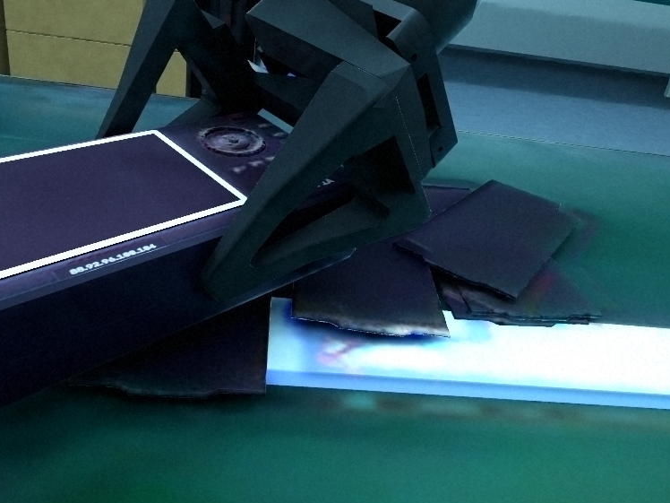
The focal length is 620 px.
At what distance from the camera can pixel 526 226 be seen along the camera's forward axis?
34.8 centimetres

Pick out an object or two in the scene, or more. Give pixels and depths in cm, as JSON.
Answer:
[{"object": "flat black cover", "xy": [490, 248], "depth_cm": 31.4}]

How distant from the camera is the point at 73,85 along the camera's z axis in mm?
493

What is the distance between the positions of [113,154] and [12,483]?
106 mm

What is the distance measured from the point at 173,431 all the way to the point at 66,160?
0.096 metres

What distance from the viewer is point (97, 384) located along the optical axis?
20.7 cm

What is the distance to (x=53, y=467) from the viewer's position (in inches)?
7.33

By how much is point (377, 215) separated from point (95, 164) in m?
0.096

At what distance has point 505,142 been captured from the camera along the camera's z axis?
0.518 meters

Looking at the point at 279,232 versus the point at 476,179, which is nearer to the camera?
the point at 279,232

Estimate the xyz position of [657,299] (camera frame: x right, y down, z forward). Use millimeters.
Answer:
(163, 24, 310)

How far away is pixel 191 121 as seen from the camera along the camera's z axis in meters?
0.260

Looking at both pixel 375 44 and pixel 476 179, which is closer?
pixel 375 44

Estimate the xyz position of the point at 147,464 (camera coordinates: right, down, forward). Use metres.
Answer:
(-0.056, 0.064, 0.191)

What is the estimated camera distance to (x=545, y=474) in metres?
0.208

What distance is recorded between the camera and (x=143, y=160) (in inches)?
8.48

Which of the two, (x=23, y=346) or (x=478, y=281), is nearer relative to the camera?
(x=23, y=346)

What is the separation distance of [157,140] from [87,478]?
0.381 feet
